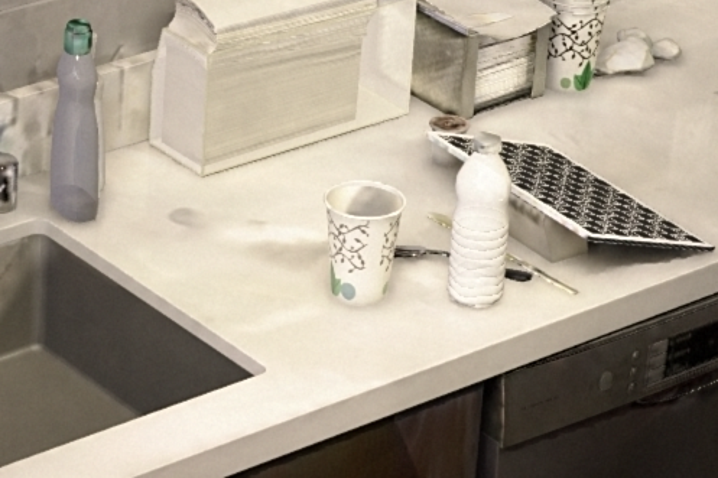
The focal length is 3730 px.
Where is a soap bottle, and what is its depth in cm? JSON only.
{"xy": [72, 104], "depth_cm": 406.7}
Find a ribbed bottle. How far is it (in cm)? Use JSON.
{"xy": [484, 256], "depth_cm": 397.8}
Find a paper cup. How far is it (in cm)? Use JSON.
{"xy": [359, 250], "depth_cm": 396.0}
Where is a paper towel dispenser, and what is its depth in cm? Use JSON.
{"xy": [228, 107], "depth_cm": 422.9}
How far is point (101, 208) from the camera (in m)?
4.15
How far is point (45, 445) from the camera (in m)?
4.01
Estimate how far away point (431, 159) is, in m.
4.33
